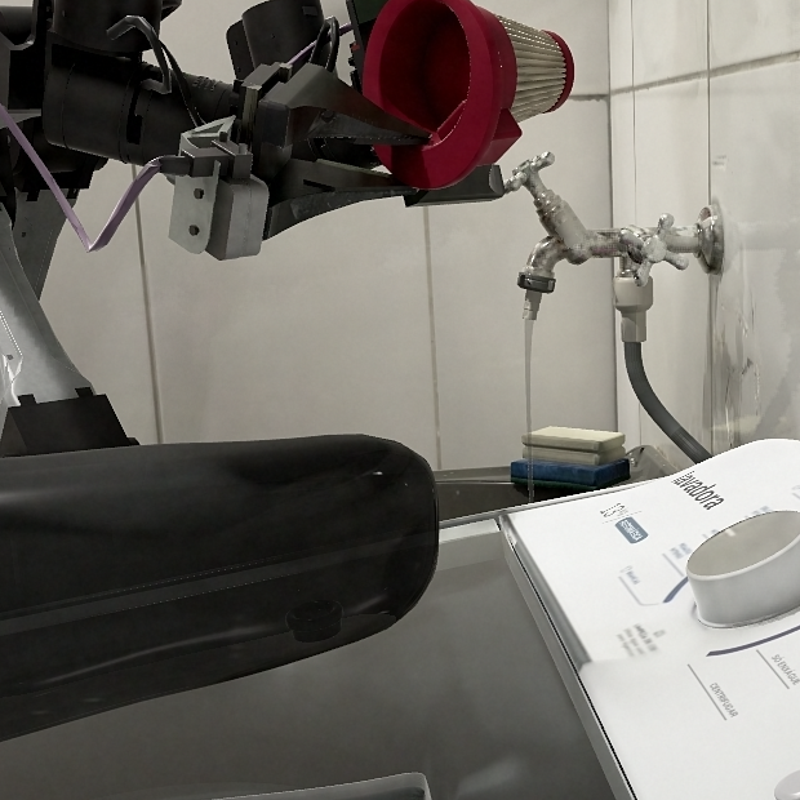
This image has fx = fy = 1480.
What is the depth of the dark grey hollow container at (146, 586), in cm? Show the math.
Actual size ≈ 11.1 cm
Edge pixels: (139, 445), (152, 699)
Size in pixels = √((152 − 139)² + (699 − 445)²) = 254 px
Distance from the camera = focal length × actual size / size in pixels = 1480 × 11.1 / 254 = 64.7 cm
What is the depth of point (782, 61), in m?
1.010
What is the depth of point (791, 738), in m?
0.480
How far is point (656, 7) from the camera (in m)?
1.384
